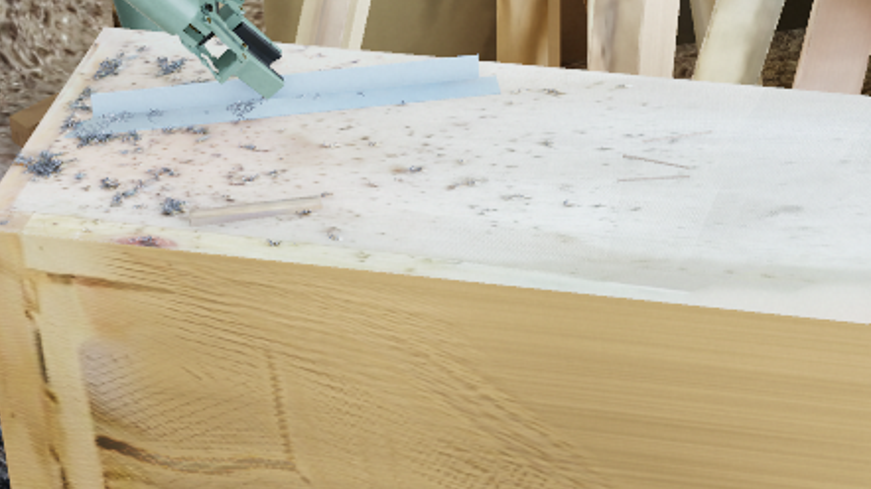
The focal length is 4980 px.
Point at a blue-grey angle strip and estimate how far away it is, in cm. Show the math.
Position in the image: (456, 73)
Edge pixels: (93, 114), (478, 75)
Apparent size = √((478 − 93)² + (114 − 75)²) = 387 px
Real size ≈ 34.9 cm
Depth = focal length × real size ÷ apparent size = 4980 × 34.9 ÷ 387 = 449.1 cm
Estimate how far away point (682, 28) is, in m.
5.25
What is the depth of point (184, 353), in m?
4.37
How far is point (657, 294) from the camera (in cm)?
416.4
